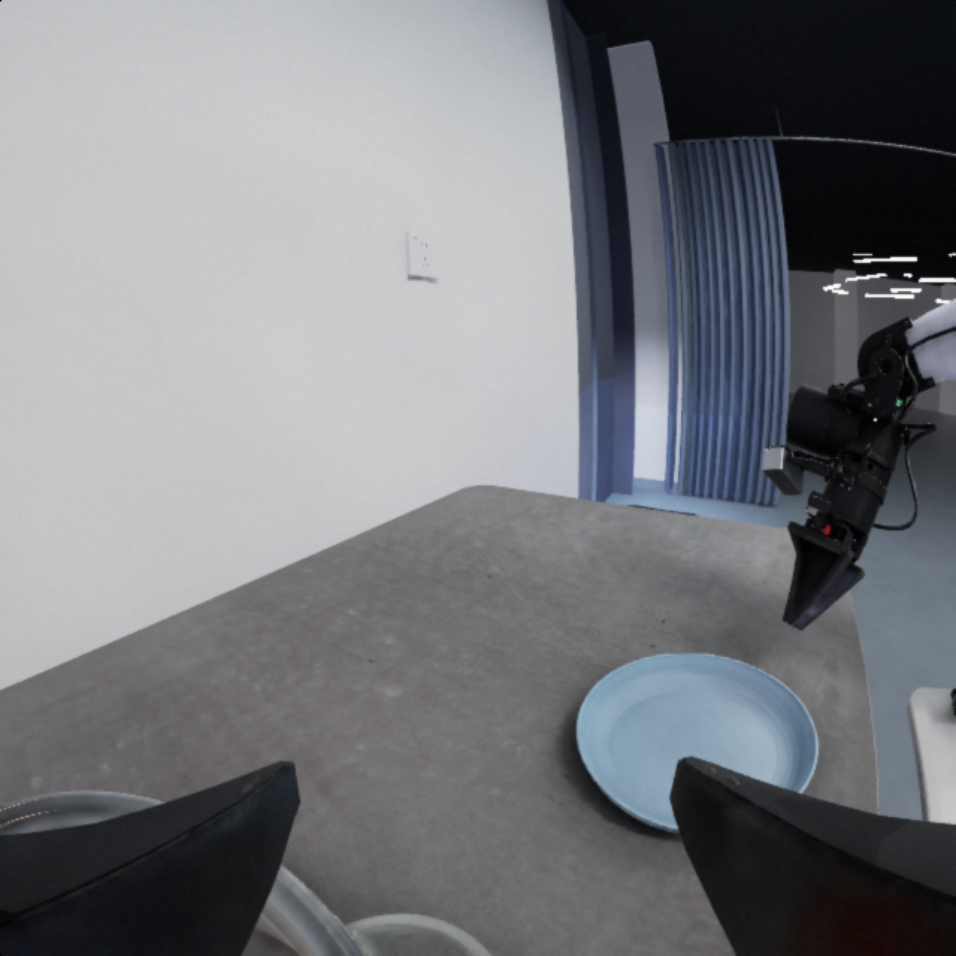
wrist-cam fingertip alignment to point 534,810:
right: 1.5 in and down: 6.6 in
offset from gripper axis to point 410,952:
left: 1.5 in and down: 8.0 in
left or right from the fingertips to point 344,781:
left
estimated depth of point 344,781:
11.4 in
depth reading for point 410,952:
6.3 in
